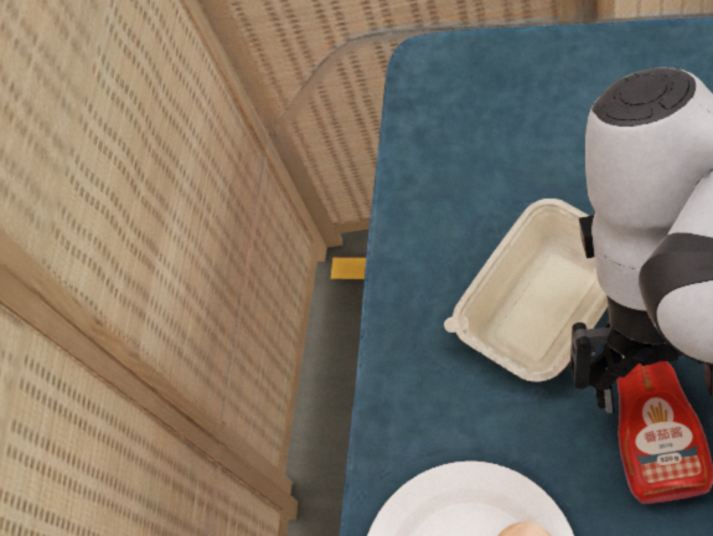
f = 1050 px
does the spot at pixel (158, 31) sit closer to the lens than the spot at pixel (629, 448) does
no
Work out whether the red ketchup bottle located at (649, 410) or the spot at pixel (294, 228) is the more distant one. Use a full sentence.
Seen from the camera, of the red ketchup bottle located at (649, 410) and the spot at pixel (294, 228) the further one is the spot at pixel (294, 228).
Determine whether the spot at pixel (292, 413) or the spot at pixel (389, 438) is closer to the camera. Use a full sentence.
Of the spot at pixel (292, 413) and the spot at pixel (389, 438), the camera is closer to the spot at pixel (389, 438).
What is the direct line distance between the red ketchup bottle located at (649, 410) and the spot at pixel (316, 34)? Answer in millimetres. Use a full sentence.
A string stretched from the red ketchup bottle located at (649, 410) to the spot at pixel (316, 34) would measure 748 mm.
Estimate the camera's range to the spot at pixel (316, 34). Answer in millimetres. Use a full sentence.
The camera is separated from the spot at pixel (316, 34) by 1468 mm.
